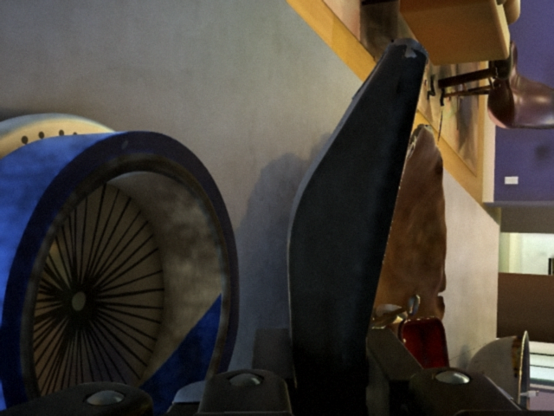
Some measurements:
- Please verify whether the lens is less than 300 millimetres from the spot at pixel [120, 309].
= yes
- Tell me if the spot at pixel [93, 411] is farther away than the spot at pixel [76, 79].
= no
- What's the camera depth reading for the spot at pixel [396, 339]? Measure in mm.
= 117
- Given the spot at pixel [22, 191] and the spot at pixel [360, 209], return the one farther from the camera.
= spot at pixel [22, 191]
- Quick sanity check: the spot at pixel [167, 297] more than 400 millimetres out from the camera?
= no
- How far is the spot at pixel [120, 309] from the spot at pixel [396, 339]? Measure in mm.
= 98
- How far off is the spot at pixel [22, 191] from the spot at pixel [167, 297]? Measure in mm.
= 83
